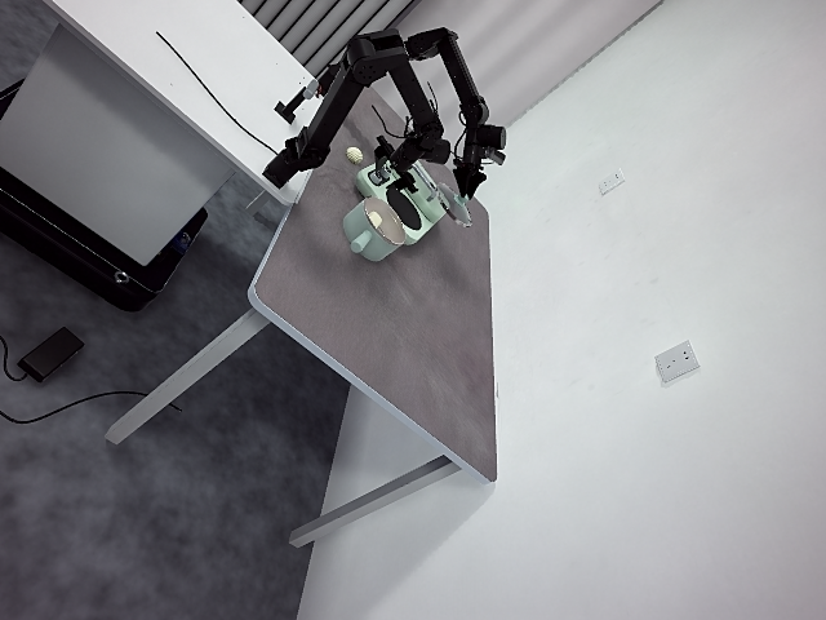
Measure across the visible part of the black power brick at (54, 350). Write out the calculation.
Actual span: about 15.9 cm
Edge pixels: (28, 373), (74, 334)
Span in the image = sqrt((74 - 28)^2 + (373 - 334)^2) = 60 px
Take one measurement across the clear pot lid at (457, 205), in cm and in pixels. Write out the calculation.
Actual span: about 15.3 cm
Edge pixels: (440, 183), (472, 223)
Span in the image = sqrt((472 - 440)^2 + (223 - 183)^2) = 51 px
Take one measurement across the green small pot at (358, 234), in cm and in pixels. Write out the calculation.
Actual span: about 15.1 cm
Edge pixels: (356, 206), (389, 253)
Span in the image = sqrt((389 - 356)^2 + (253 - 206)^2) = 57 px
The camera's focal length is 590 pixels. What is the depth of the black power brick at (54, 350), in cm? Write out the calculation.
Distance from the camera = focal length * actual span / span in the image = 590 * 15.9 / 60 = 156.3 cm
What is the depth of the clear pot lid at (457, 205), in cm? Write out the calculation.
Distance from the camera = focal length * actual span / span in the image = 590 * 15.3 / 51 = 177.0 cm
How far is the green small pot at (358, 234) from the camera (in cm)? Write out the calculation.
Distance from the camera = focal length * actual span / span in the image = 590 * 15.1 / 57 = 156.3 cm
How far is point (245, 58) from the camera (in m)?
1.637
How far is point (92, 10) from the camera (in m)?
1.245
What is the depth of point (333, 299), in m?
1.365
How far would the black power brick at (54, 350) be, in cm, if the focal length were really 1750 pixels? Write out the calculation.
Distance from the camera = focal length * actual span / span in the image = 1750 * 15.9 / 60 = 463.8 cm
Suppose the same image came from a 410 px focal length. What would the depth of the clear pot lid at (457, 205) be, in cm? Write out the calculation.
Distance from the camera = focal length * actual span / span in the image = 410 * 15.3 / 51 = 123.0 cm
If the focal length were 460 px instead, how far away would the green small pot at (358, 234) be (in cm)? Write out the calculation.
Distance from the camera = focal length * actual span / span in the image = 460 * 15.1 / 57 = 121.9 cm
